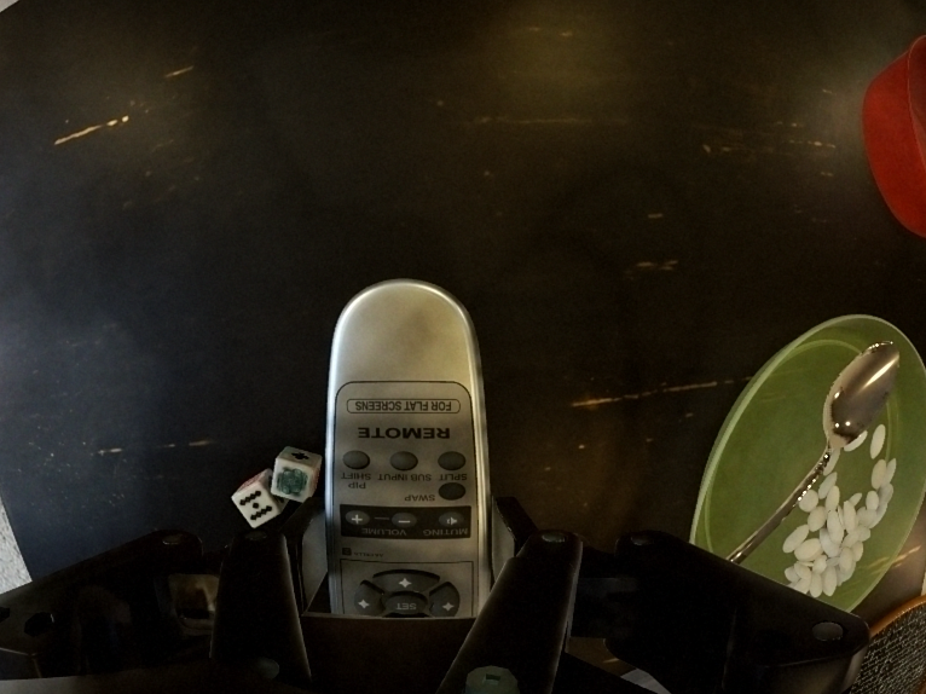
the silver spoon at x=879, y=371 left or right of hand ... right
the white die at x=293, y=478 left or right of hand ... left
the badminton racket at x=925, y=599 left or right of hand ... right
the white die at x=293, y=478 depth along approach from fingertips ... 3.5 centimetres
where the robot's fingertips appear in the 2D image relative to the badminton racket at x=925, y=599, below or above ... above
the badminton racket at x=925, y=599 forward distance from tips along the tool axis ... 6.6 centimetres
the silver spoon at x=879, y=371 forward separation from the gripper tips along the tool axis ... 3.6 centimetres
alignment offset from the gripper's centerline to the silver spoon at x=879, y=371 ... right by 23.8 centimetres, then up by 4.9 centimetres
